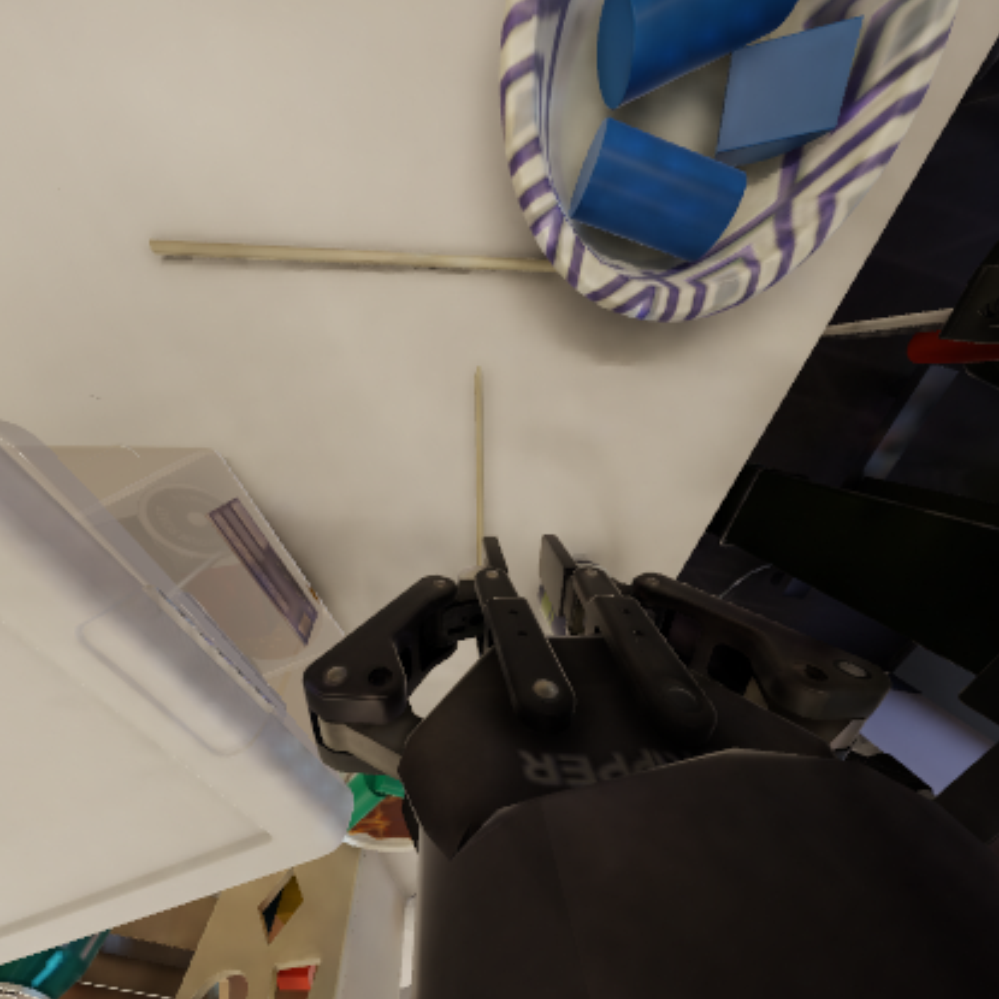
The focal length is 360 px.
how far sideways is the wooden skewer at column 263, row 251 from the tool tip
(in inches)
4.6 inches left, approximately.
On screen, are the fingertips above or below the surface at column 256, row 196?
The fingertips appear below the surface at column 256, row 196 in the 2D image.
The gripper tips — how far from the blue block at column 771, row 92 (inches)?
7.9 inches.
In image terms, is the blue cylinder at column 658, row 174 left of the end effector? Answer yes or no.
No
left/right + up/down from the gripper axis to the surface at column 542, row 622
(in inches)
The in-plane displacement from the gripper axis to the surface at column 542, row 622 amounts to 1.4 inches right and 3.3 inches down.
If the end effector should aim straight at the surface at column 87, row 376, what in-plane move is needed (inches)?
Move 8.8 inches left and 3.0 inches up.
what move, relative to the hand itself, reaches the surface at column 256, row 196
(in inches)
I'd say 4.7 inches left, 5.9 inches up and 2.3 inches forward.
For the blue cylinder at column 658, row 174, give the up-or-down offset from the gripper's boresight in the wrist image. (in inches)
Should be 5.7 inches up.
